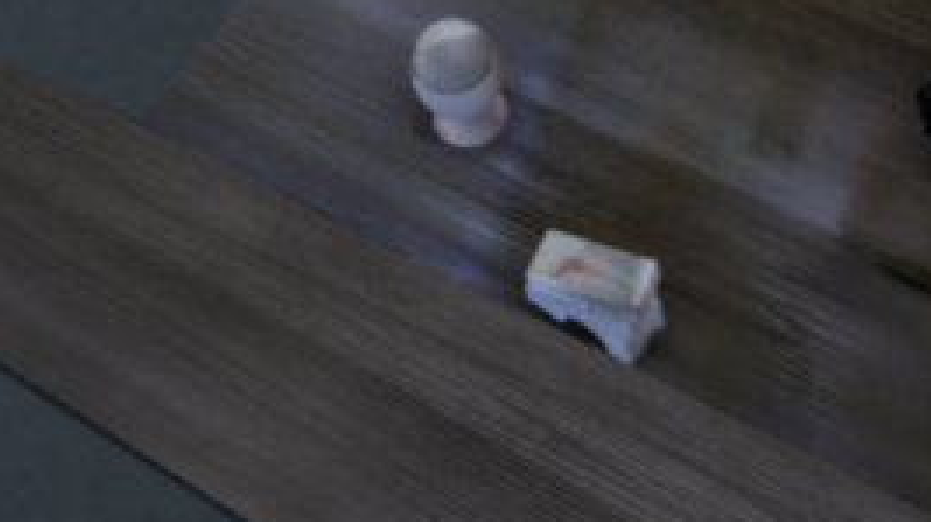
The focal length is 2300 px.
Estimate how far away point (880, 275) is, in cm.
117.5
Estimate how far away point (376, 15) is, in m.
1.348
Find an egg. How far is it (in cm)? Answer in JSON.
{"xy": [453, 54], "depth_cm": 122.3}
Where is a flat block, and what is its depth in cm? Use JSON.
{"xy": [614, 271], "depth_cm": 114.0}
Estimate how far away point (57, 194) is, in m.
1.157
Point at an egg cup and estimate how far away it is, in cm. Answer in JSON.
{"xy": [484, 117], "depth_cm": 127.4}
